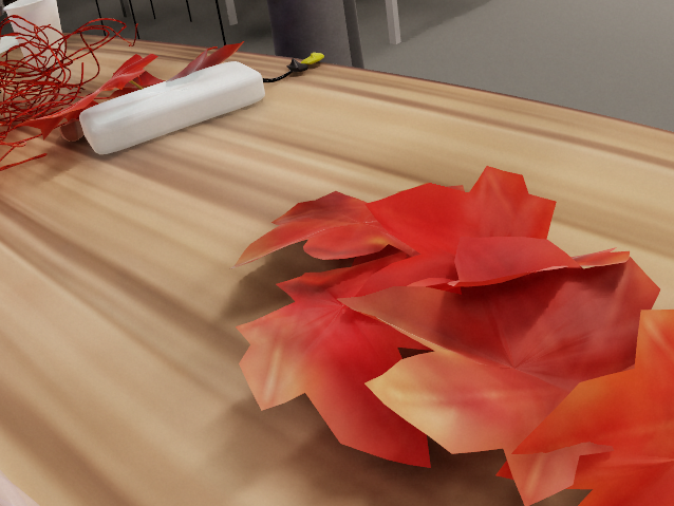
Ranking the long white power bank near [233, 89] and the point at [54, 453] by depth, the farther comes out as the long white power bank near [233, 89].
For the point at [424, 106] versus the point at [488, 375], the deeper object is the point at [424, 106].
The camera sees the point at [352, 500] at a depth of 228mm.
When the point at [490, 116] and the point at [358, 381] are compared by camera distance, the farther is the point at [490, 116].
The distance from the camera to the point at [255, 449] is 252mm.
